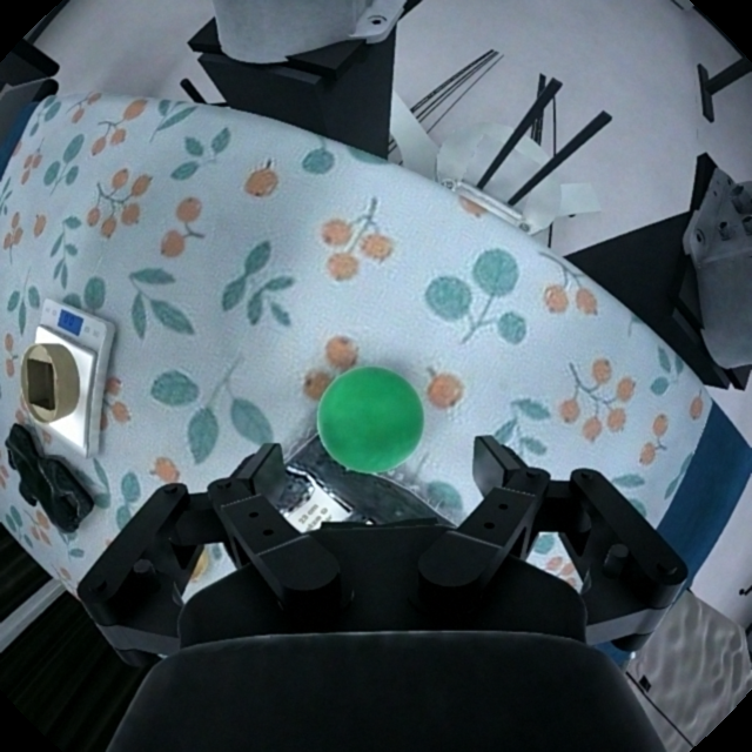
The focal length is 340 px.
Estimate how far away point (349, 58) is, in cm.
17.9
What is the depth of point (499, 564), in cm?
6.0
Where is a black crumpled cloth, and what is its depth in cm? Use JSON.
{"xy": [38, 484], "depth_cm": 22.3}
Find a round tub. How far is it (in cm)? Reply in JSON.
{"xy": [44, 382], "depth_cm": 19.7}
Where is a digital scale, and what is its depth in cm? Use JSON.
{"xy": [61, 321], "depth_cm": 20.2}
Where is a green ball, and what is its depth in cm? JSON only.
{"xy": [371, 432], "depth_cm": 16.3}
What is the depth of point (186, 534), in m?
0.09
